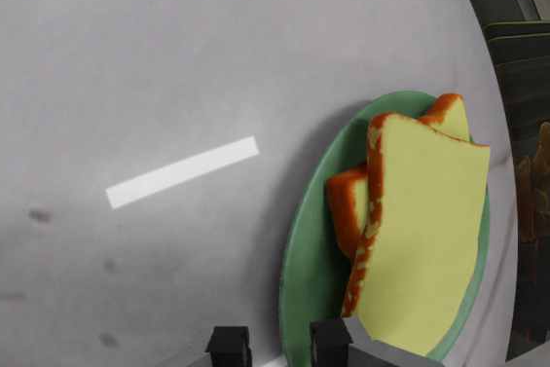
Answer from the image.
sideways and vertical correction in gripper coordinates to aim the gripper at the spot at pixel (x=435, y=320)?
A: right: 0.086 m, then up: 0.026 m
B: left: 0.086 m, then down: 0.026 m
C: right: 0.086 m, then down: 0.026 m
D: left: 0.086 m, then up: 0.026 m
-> C
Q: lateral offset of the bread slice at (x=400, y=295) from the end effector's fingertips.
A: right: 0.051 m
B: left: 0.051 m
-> A
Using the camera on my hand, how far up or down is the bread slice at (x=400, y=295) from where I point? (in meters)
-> Up: 0.002 m.
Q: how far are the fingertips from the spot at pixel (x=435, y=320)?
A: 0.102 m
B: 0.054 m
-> A
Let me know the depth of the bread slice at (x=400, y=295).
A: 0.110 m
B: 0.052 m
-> A
